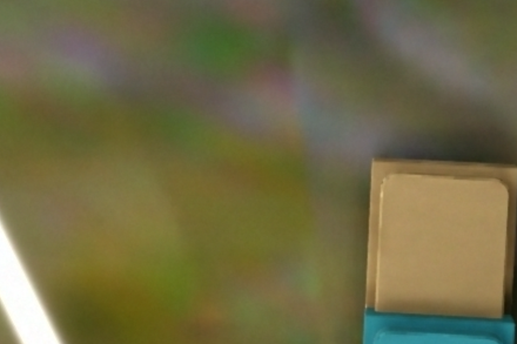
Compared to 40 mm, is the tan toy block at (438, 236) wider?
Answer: No
